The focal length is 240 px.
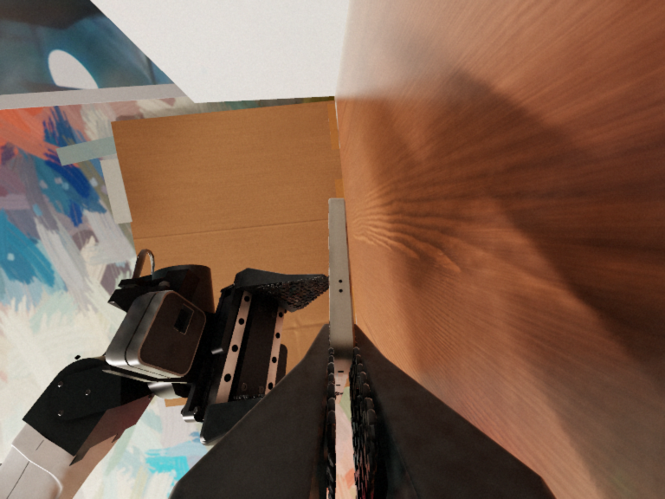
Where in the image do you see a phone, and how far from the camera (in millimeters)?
(337, 295), 87 millimeters

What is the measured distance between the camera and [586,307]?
8.1cm

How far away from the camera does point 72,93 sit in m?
0.626

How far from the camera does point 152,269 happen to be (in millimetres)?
303

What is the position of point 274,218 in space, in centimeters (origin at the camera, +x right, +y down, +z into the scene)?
(-16.2, -8.6, 67.2)

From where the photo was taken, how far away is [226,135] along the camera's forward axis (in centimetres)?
64.5

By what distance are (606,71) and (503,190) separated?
0.157 feet

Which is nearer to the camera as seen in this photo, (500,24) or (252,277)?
(500,24)

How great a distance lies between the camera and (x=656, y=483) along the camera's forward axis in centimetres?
6.8

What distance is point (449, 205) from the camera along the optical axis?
155mm

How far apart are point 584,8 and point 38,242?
1.063m

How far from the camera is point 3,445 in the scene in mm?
709

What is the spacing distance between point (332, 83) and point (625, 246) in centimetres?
65.2

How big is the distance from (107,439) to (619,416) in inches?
14.22

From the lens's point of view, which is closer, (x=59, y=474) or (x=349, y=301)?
(x=349, y=301)

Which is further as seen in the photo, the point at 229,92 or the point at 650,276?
the point at 229,92

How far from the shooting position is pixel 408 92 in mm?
198

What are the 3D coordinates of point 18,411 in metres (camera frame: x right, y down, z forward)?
(-0.921, 0.474, 0.702)
